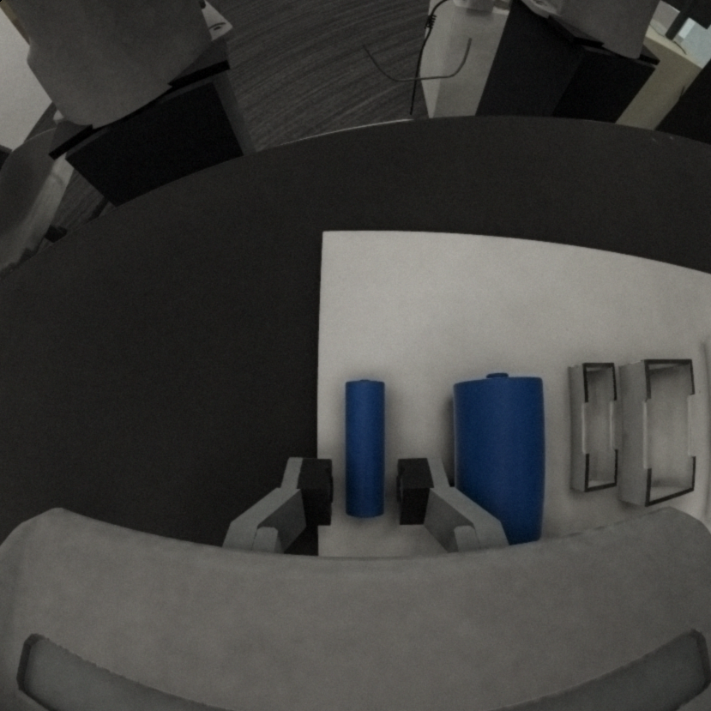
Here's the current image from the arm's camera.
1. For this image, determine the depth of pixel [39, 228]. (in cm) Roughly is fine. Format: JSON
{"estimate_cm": 55}
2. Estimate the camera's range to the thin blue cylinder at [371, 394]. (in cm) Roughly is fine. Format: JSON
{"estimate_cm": 12}
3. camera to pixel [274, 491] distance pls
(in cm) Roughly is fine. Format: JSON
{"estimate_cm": 10}
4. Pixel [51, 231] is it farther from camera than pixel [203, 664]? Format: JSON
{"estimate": true}
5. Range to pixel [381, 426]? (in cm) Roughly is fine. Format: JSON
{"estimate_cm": 12}
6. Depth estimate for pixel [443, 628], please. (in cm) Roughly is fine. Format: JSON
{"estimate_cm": 5}
